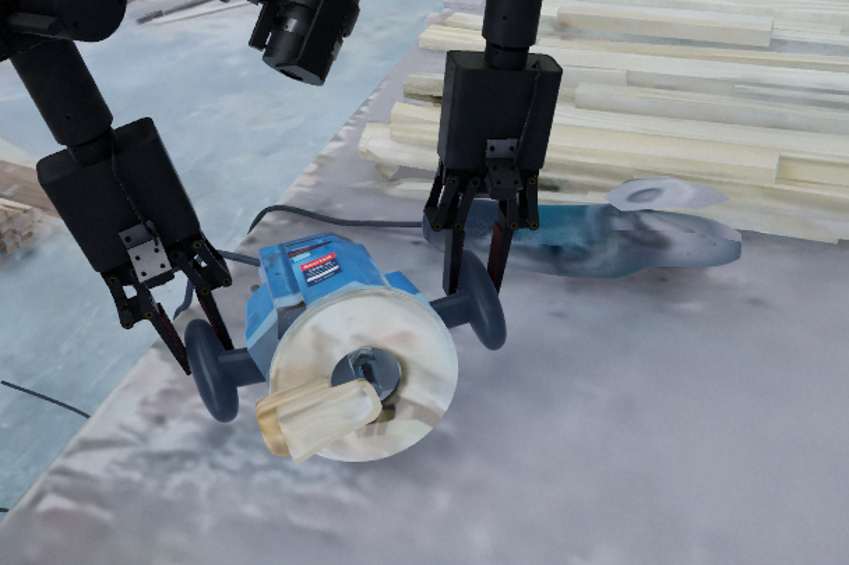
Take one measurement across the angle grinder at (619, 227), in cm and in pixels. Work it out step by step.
True size ≈ 9.2 cm
Endpoints: (615, 188), (626, 276)
Size in the image = √((626 − 615)² + (276 − 188)²) = 89 px
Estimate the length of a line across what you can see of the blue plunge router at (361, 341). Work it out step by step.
True size ≈ 27.6 cm
Endpoints: (195, 385), (501, 306)
Size in the image = √((501 − 195)² + (385 − 306)²) = 316 px
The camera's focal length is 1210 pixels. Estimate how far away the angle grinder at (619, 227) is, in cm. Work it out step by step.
Distance from the camera = focal length × true size ÷ size in the image = 1210 × 9.2 ÷ 89 = 125.1 cm
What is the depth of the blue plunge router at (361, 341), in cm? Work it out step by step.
Distance from the camera = focal length × true size ÷ size in the image = 1210 × 27.6 ÷ 316 = 105.7 cm
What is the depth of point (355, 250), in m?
1.184
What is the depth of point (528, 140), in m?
1.062
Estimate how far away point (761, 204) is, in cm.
129.4
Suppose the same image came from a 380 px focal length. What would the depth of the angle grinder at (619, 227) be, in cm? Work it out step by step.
Distance from the camera = focal length × true size ÷ size in the image = 380 × 9.2 ÷ 89 = 39.3 cm
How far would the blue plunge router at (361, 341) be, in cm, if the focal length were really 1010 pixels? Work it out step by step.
Distance from the camera = focal length × true size ÷ size in the image = 1010 × 27.6 ÷ 316 = 88.2 cm
